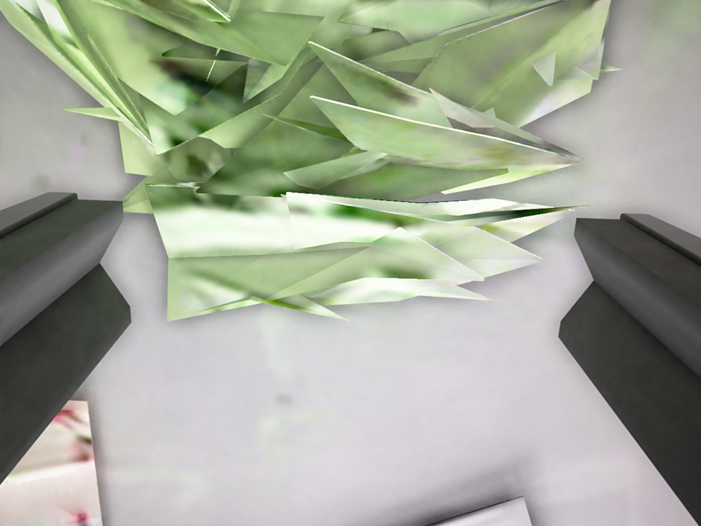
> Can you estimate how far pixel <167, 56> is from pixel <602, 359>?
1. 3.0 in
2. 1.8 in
1
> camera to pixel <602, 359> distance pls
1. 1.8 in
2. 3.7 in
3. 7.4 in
2
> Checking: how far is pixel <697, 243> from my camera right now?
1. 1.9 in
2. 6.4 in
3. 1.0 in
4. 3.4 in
4
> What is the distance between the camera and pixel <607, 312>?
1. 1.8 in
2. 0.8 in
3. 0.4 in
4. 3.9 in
4
